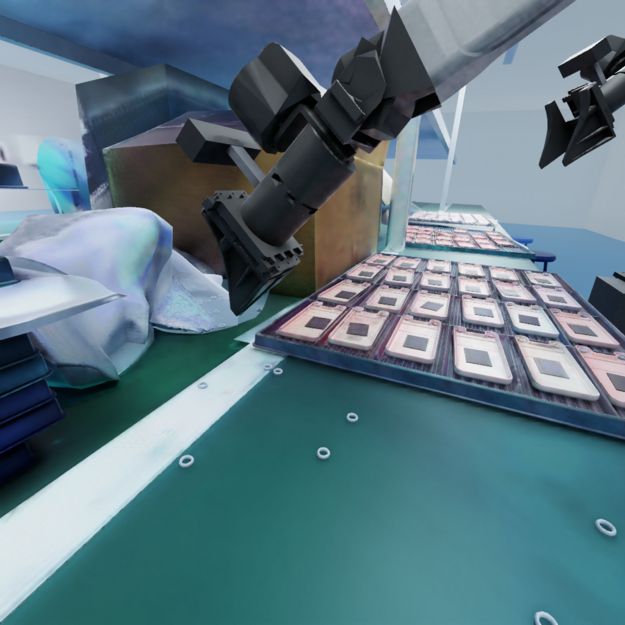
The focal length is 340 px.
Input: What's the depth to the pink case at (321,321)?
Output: 370 mm
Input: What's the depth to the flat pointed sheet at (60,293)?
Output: 172 mm
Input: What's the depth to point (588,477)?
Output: 198 mm
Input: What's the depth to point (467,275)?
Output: 599 mm
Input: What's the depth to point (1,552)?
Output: 145 mm
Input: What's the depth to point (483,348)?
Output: 323 mm
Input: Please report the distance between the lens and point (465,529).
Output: 165 mm
